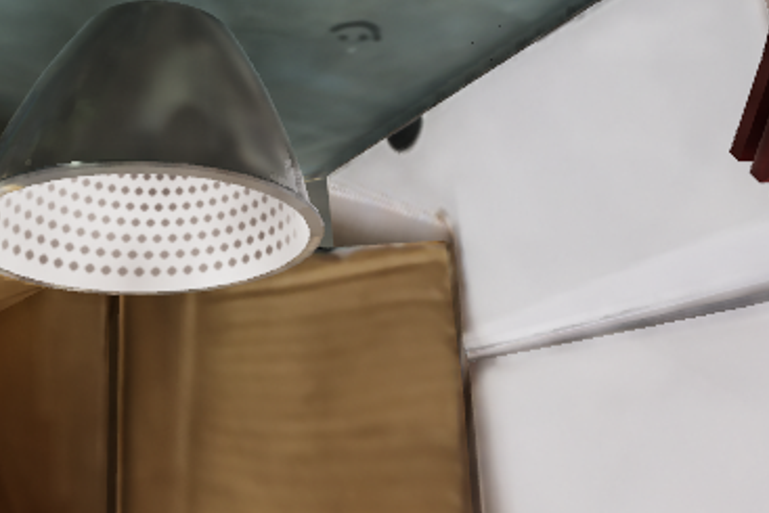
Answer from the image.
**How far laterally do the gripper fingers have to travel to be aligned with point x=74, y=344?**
8.0 cm to the left

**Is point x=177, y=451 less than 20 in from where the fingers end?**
Yes

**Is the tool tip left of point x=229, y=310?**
No

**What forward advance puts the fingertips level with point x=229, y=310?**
11.8 cm

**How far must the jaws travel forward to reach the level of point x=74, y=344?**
17.0 cm

